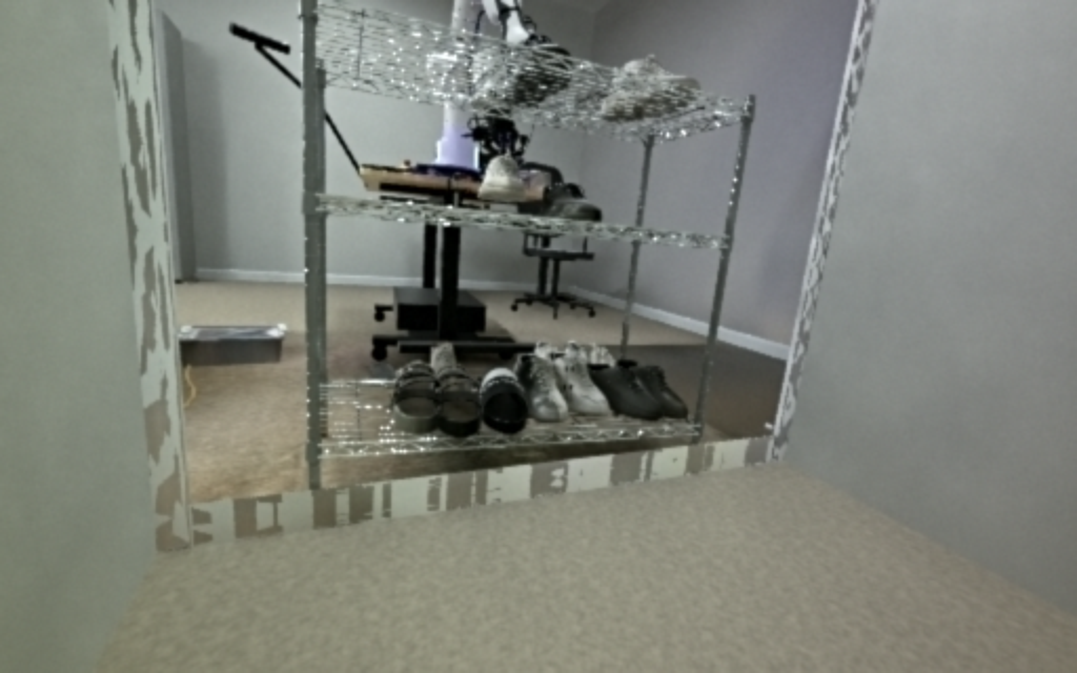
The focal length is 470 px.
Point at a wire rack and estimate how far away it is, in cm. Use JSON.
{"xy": [312, 125], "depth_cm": 73.0}
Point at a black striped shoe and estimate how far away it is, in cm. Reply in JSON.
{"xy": [501, 400], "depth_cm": 110.3}
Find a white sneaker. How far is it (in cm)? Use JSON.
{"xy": [501, 167], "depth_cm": 122.0}
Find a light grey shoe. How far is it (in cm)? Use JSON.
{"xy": [533, 373], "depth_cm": 112.0}
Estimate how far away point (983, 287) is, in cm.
90.3
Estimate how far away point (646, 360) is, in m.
2.341
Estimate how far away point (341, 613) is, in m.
0.671
